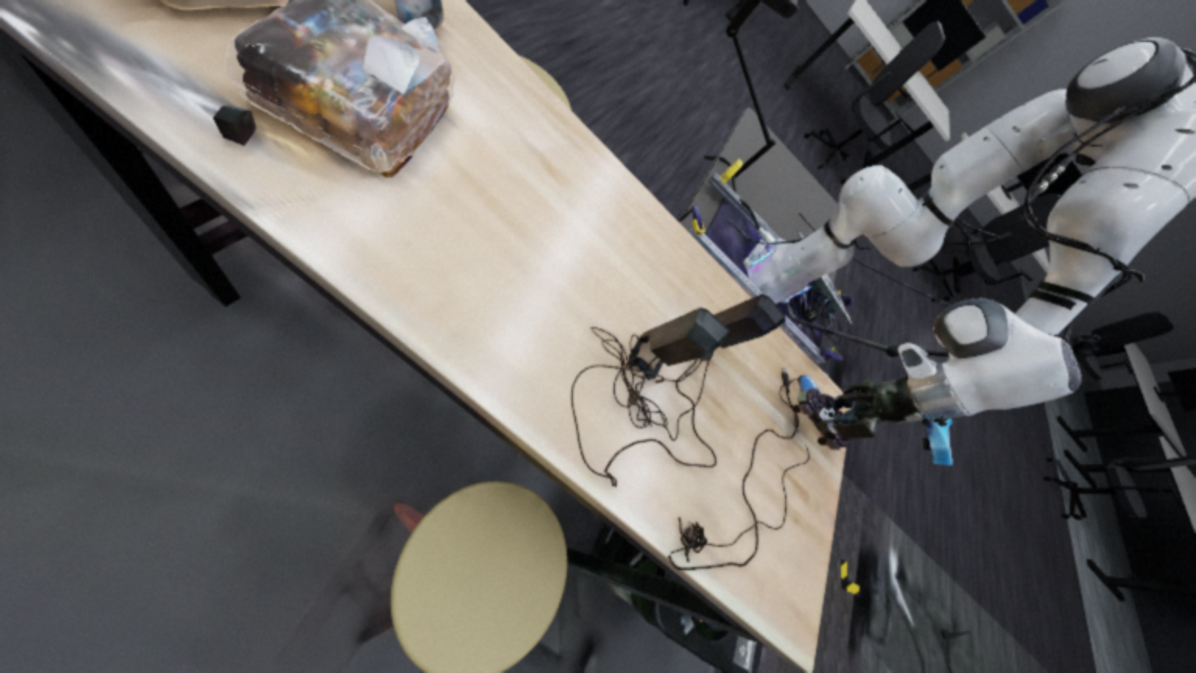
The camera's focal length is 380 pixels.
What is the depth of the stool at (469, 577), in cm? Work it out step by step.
Real span: about 33.2 cm
Endpoints: (392, 577), (566, 577)
Span in the image = 566 - 392 = 174 px
Depth = focal length * real span / span in the image = 380 * 33.2 / 174 = 72.5 cm
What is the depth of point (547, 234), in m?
0.669
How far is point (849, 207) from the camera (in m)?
0.839
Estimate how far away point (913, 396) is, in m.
0.630
